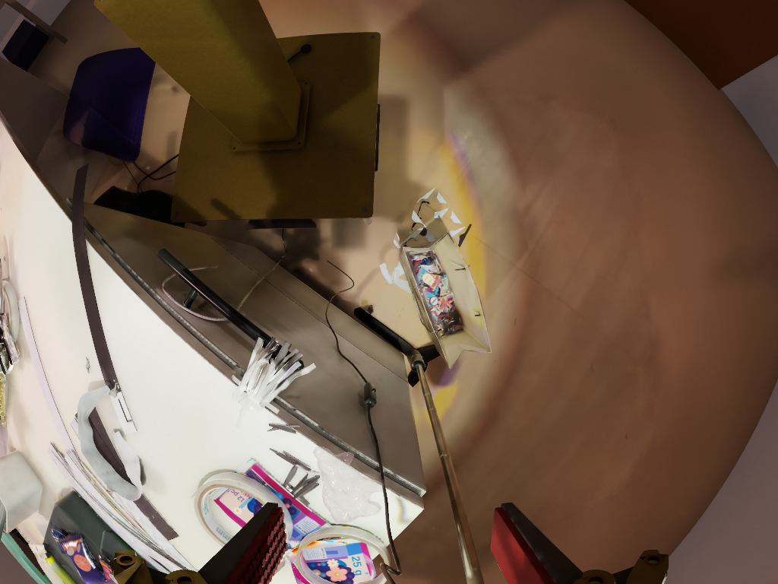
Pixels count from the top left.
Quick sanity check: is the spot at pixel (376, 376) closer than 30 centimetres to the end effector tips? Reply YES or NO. NO
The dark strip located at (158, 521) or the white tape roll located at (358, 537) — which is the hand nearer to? white tape roll
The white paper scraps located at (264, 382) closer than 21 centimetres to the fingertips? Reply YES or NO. YES
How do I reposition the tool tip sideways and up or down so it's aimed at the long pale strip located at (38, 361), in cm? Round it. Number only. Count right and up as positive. -41, 3
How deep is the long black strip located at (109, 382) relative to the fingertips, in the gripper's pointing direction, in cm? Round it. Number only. 13
